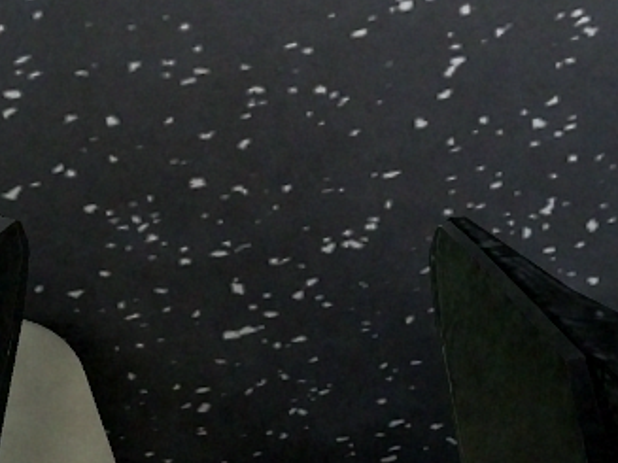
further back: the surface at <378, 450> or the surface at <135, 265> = surface at <378, 450>
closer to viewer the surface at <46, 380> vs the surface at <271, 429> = surface at <46, 380>
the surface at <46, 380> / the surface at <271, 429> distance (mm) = 111
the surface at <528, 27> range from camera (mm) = 292
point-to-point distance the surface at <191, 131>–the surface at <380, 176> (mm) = 70
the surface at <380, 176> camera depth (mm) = 307
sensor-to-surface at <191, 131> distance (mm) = 291
